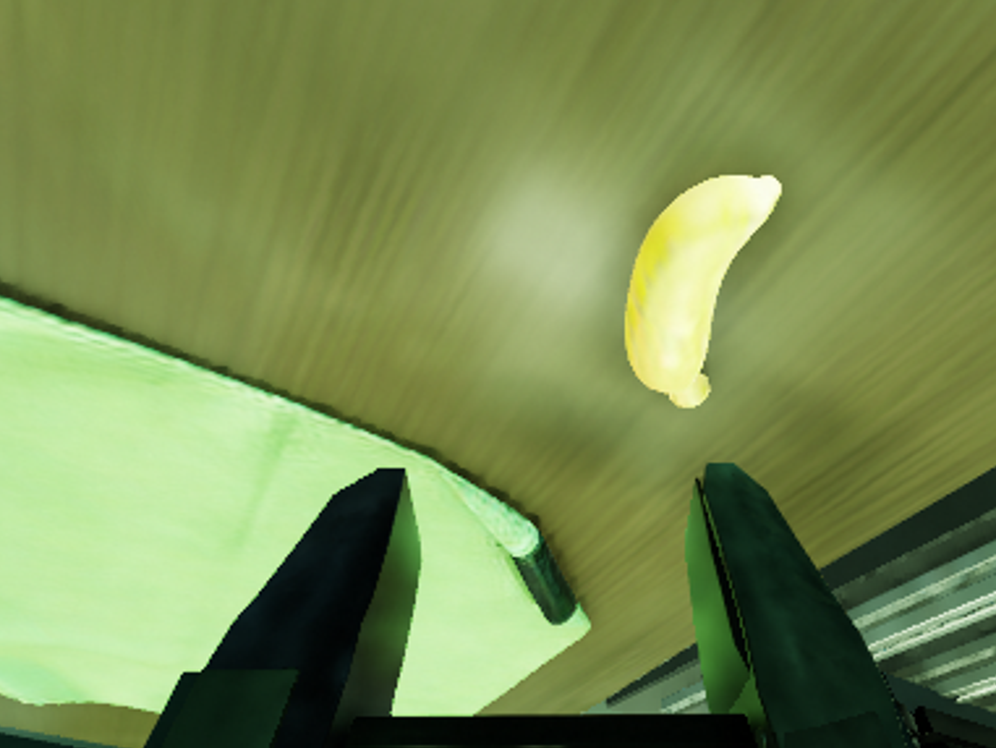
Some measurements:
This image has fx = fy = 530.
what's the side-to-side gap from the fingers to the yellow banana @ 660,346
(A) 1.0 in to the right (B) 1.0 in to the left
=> (A) 1.0 in to the right
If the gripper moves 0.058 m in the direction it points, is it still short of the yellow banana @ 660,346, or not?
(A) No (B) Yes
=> (A) No
